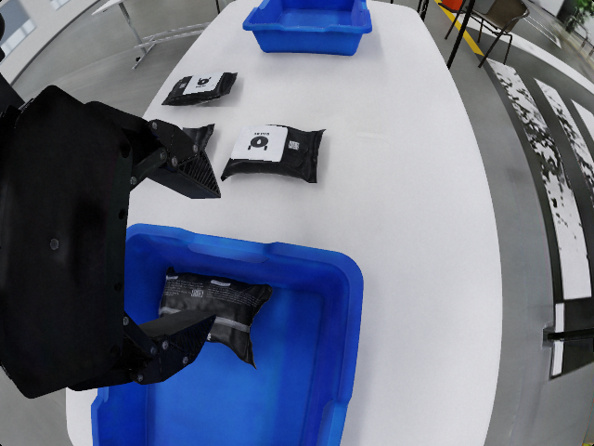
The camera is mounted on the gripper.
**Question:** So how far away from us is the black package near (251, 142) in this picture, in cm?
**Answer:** 29.8 cm from the camera.

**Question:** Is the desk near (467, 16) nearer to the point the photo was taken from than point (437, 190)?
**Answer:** No.

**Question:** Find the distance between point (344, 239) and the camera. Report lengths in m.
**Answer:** The depth is 0.285 m.

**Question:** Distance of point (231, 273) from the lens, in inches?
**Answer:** Roughly 10.1 in.

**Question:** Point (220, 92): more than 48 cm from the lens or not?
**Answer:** No.

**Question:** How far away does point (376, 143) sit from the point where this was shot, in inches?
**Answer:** About 13.1 in from the camera.

